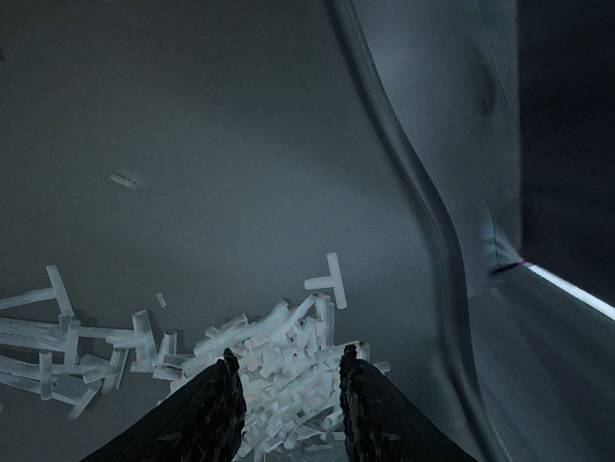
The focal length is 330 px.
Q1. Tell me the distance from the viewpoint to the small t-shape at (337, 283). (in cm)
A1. About 10.5 centimetres

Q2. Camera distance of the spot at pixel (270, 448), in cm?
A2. About 10.6 centimetres

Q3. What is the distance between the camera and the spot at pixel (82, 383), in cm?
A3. About 11.5 centimetres

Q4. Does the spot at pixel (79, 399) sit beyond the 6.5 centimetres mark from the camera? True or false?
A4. True

